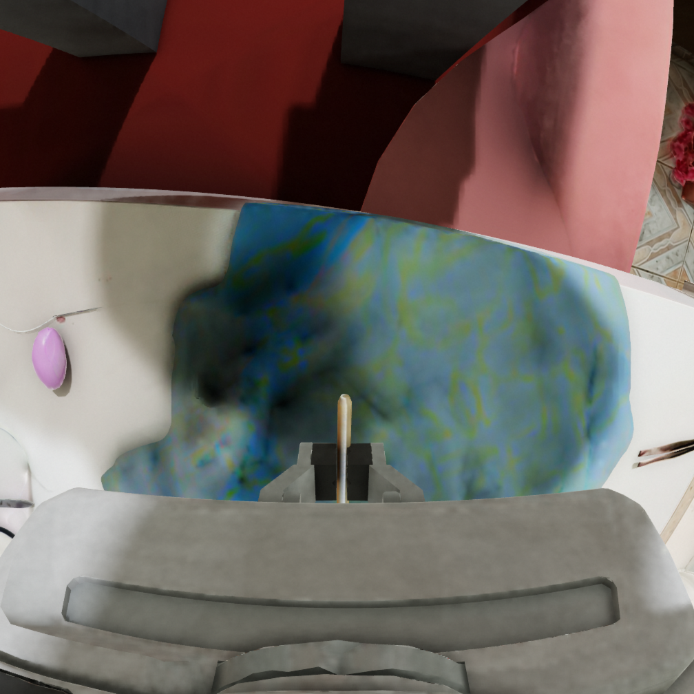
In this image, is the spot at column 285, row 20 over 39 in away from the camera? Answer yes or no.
no
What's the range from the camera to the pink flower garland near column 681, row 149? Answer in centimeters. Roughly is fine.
99 cm
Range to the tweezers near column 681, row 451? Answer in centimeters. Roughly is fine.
28 cm
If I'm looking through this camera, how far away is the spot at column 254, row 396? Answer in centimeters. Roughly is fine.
23 cm
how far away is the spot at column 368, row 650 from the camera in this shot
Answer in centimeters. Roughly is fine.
7 cm
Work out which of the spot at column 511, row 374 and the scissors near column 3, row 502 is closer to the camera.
the spot at column 511, row 374
